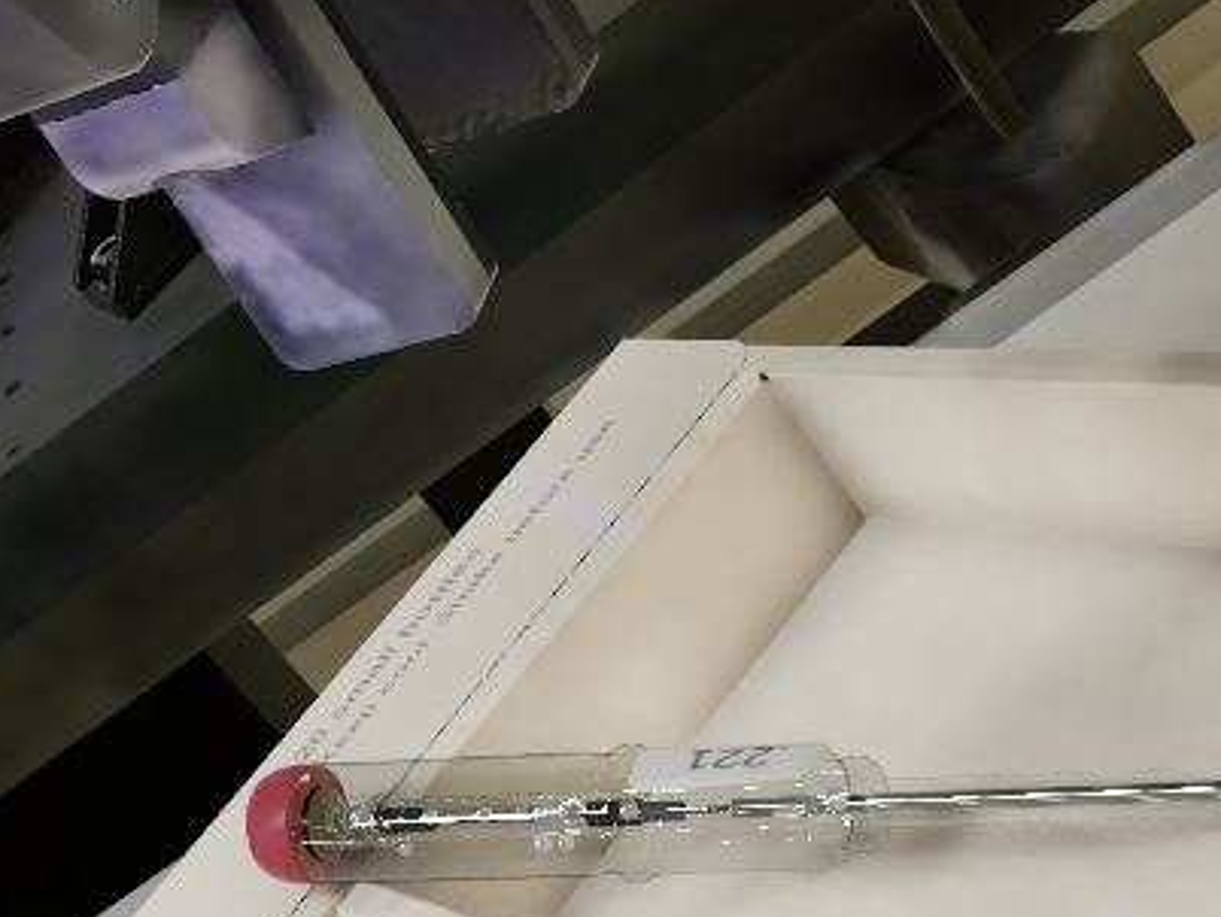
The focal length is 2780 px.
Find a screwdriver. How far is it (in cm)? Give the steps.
Location: (697, 806)
Edge pixels: (761, 744), (763, 870)
Size in pixels = √((763 − 761)² + (870 − 744)²) = 126 px
Real size ≈ 1.4 cm
Depth = focal length × real size / size in pixels = 2780 × 1.4 / 126 = 30.9 cm
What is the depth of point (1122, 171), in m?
0.464
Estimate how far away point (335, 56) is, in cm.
23.6
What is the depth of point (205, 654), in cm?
59.8
